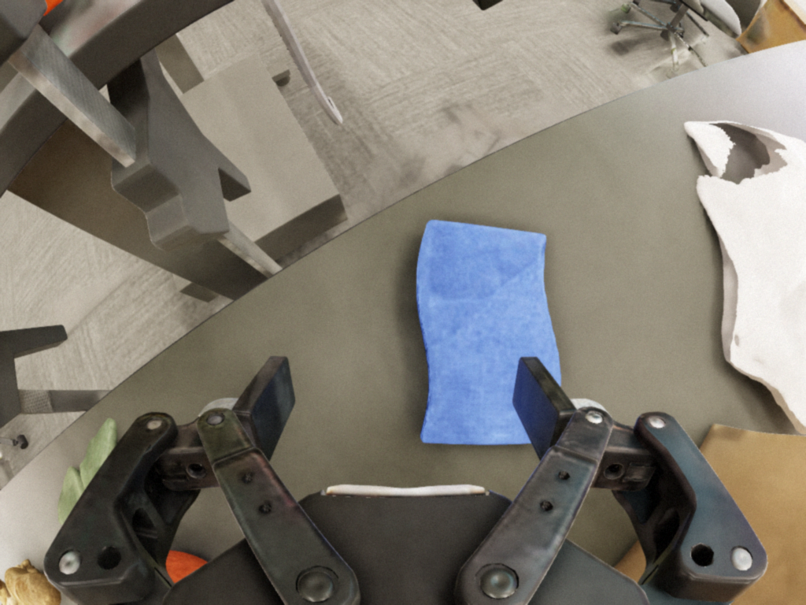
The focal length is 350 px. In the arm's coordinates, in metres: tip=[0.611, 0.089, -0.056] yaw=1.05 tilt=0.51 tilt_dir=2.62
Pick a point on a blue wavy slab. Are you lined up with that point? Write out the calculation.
Blue wavy slab: at (486, 287)
Going straight down, the gripper lands at: (403, 365)
Offset right in the picture ≈ 0.041 m
Offset up in the picture ≈ 0.037 m
Picture right, in the arm's axes = (cos(yaw), sin(yaw)) = (cos(1.05), sin(1.05)) = (0.498, 0.867)
Picture up, in the arm's axes = (-sin(yaw), cos(yaw)) = (-0.867, 0.498)
Move = offset right × picture right + offset up × picture up = 0.041 × (0.498, 0.867) + 0.037 × (-0.867, 0.498) = (-0.012, 0.054) m
New position = tip + move = (0.611, 0.089) + (-0.012, 0.054) = (0.599, 0.143) m
Length of the move = √((-0.012)² + 0.054²) = 0.055 m
Lined up (within 0.02 m)? 0.055 ≥ 0.02, so no
